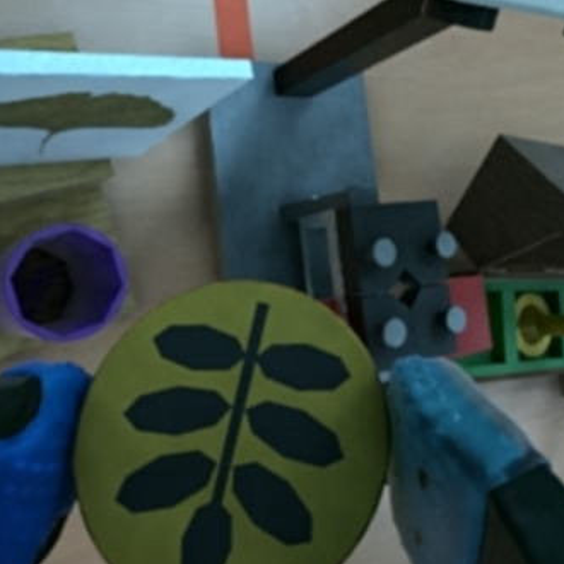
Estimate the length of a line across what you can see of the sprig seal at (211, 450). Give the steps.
Physical size ≈ 4.0 cm
Edge pixels: (73, 450), (390, 450)
Size in pixels = 390 - 73 = 317 px
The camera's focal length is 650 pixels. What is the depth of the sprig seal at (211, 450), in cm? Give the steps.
Distance from the camera = focal length * physical size / size in pixels = 650 * 4.0 / 317 = 8.2 cm
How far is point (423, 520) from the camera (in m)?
0.076
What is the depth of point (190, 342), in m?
0.086
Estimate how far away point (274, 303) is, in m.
0.089
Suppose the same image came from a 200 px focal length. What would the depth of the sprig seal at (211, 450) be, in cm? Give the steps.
Distance from the camera = focal length * physical size / size in pixels = 200 * 4.0 / 317 = 2.5 cm
